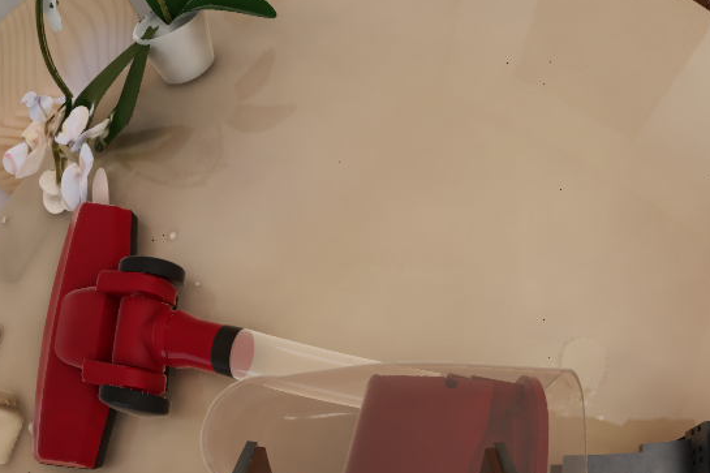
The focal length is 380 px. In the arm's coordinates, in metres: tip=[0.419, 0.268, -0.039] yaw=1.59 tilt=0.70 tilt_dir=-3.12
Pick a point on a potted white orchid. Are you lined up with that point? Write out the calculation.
Potted white orchid: pixel (186, 56)
Going straight down, the gripper lands at: (376, 451)
Error right in the image ≈ -0.219 m
Error up in the image ≈ 0.367 m
Image right, in the arm's axes = (cos(yaw), sin(yaw)) = (cos(1.59), sin(1.59)) = (-0.019, 1.000)
Image up, in the arm's axes = (-sin(yaw), cos(yaw)) = (-1.000, -0.019)
Move = error right · image right + error up · image up = -0.219 · (-0.019, 1.000) + 0.367 · (-1.000, -0.019) = (-0.363, -0.226) m
New position = tip + move = (0.419, 0.268) + (-0.363, -0.226) = (0.056, 0.042) m
Distance to move = √((-0.363)² + (-0.226)²) = 0.428 m
Lined up (within 0.02 m)? 0.428 ≥ 0.02, so no
